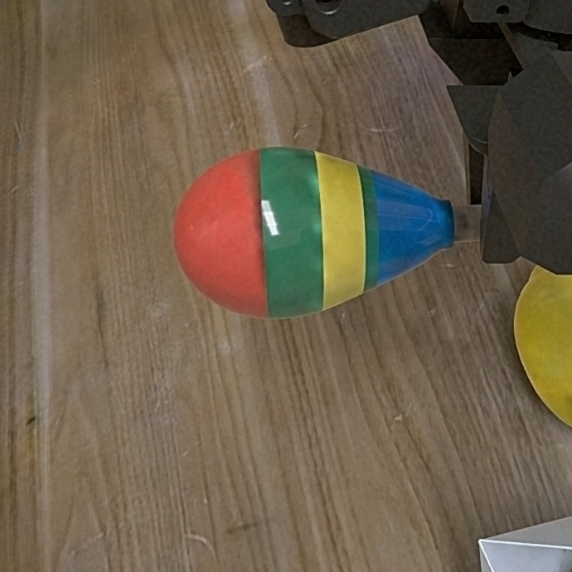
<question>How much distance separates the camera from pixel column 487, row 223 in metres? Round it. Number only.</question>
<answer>0.24</answer>
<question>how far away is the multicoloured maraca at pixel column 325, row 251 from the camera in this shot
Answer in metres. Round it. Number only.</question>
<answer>0.24</answer>
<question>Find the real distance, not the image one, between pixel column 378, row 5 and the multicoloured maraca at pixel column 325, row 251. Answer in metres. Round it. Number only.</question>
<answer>0.09</answer>
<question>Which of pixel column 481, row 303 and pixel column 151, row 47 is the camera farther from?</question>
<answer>pixel column 151, row 47</answer>
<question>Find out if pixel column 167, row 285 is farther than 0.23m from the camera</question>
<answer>Yes.</answer>
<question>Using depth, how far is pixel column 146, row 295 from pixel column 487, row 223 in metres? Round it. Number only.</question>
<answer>0.30</answer>
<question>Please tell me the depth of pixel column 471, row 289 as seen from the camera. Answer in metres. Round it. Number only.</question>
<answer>0.44</answer>
